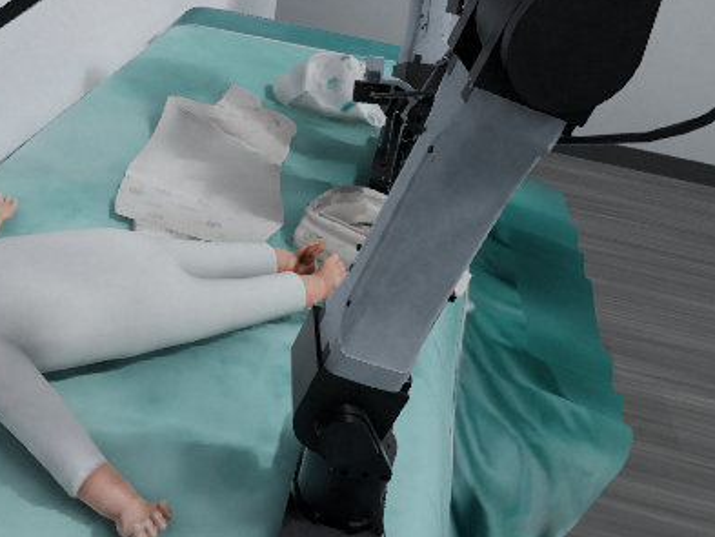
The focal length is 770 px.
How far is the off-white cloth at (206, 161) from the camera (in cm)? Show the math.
Real size ≈ 19.8 cm
Edges: (138, 152), (281, 172)
Apparent size = √((281 - 138)² + (172 - 152)²) = 144 px
Distance from the camera = focal length · real size / apparent size = 770 · 19.8 / 144 = 105.9 cm
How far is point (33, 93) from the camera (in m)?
1.172
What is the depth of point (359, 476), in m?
0.497
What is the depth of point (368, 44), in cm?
168.3
